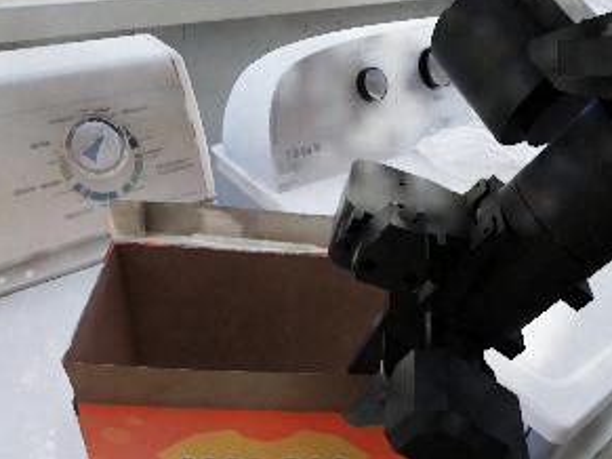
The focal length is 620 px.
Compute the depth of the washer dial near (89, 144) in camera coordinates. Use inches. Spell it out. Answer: Twenty-nine inches
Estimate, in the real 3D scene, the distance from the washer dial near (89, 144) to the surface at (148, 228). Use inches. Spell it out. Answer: Ten inches
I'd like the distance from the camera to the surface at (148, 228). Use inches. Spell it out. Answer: Twenty inches
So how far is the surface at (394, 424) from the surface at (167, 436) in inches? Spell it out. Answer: Eight inches
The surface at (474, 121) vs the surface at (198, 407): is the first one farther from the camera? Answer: Yes
